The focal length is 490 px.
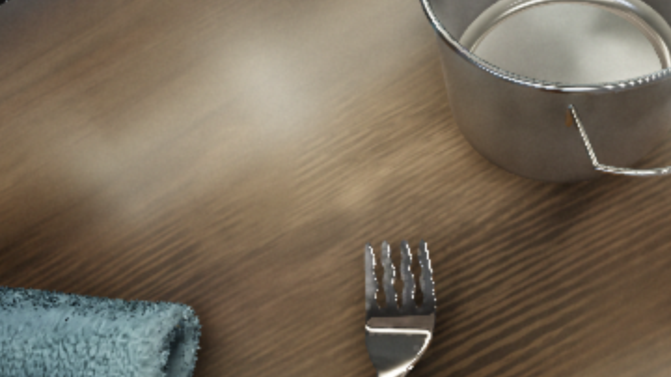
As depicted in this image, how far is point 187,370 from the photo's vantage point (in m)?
0.184

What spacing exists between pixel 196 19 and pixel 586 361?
0.237 metres

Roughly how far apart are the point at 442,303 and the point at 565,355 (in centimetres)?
4.5

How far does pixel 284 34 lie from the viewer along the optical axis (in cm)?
24.4

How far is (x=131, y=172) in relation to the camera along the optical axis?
0.788 ft

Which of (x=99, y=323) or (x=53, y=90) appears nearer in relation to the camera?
(x=99, y=323)

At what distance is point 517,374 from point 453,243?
0.051m

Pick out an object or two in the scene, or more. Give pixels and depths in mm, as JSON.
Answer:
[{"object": "fork", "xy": [388, 333], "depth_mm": 161}, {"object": "steel pot", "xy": [604, 13], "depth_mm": 194}]

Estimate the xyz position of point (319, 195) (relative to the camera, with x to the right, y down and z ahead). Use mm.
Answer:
(-5, 3, 204)

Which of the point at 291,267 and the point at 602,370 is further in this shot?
the point at 291,267

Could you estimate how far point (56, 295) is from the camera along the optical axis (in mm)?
204

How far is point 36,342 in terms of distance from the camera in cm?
18.6

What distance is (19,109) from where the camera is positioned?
280mm

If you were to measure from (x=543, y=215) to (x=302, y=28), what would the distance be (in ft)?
0.467

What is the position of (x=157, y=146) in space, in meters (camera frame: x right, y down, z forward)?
(-0.079, -0.018, 0.242)

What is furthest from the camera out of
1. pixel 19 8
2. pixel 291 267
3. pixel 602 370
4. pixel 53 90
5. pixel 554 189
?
pixel 19 8

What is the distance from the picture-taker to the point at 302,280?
192 millimetres

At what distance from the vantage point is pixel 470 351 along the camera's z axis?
0.161m
